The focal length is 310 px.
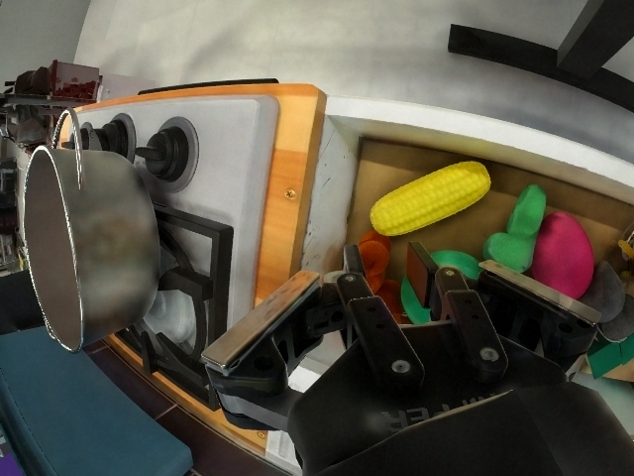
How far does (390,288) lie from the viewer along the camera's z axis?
213 mm

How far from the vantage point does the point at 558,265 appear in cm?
15.0

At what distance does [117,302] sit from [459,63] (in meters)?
0.759

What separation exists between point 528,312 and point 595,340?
0.167m

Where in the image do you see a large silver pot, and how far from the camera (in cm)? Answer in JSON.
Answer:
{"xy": [108, 280], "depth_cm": 12.9}

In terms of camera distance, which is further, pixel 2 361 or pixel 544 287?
pixel 2 361

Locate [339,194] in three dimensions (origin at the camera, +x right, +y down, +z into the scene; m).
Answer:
(0.016, -0.030, 0.213)

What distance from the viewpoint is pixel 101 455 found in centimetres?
13.7

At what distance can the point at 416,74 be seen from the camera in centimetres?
62.7

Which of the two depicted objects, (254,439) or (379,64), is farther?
(379,64)

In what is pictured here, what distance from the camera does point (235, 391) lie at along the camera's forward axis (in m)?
0.077

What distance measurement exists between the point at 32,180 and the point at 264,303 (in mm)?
201

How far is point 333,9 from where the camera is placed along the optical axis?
67.4 centimetres

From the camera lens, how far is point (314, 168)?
0.555 feet

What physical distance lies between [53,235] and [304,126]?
21.6 centimetres

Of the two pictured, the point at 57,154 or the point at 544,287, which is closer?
the point at 544,287

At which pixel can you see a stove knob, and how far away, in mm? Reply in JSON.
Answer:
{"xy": [162, 162], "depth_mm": 164}

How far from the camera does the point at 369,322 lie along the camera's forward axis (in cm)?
8.9

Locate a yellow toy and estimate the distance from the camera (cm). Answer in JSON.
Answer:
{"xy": [392, 214], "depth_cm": 20.0}

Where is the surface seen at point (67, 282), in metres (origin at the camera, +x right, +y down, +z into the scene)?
(-0.201, 0.036, 0.190)
